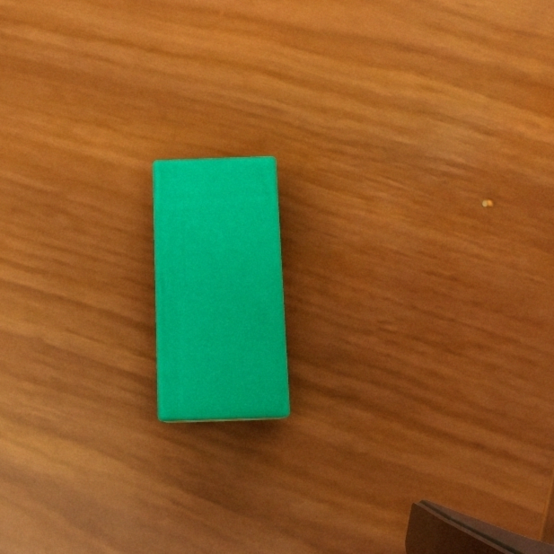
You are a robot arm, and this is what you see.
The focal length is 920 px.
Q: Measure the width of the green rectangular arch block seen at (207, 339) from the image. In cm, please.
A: Approximately 2.9cm
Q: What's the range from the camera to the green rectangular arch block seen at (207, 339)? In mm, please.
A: Approximately 204mm
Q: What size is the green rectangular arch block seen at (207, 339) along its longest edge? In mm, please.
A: Approximately 60mm
